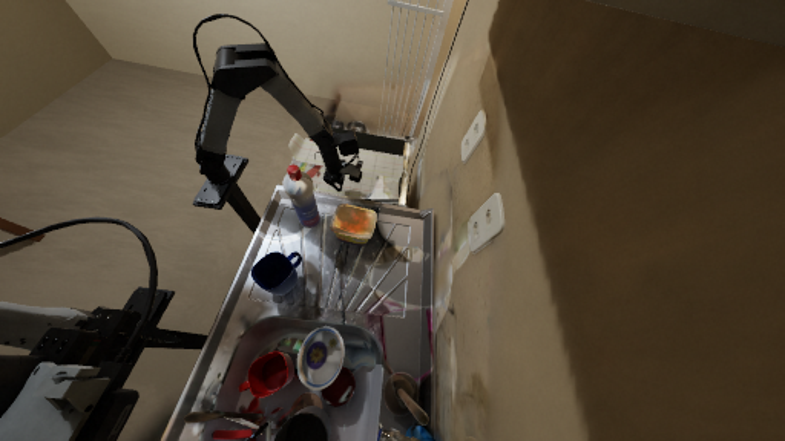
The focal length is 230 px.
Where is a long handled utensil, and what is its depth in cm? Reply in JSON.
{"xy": [402, 388], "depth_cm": 49.8}
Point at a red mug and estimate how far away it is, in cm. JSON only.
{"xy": [261, 369], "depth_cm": 63.7}
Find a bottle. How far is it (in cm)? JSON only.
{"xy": [310, 212], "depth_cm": 65.4}
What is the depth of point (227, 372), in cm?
52.9
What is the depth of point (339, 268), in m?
0.680
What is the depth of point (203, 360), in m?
0.526
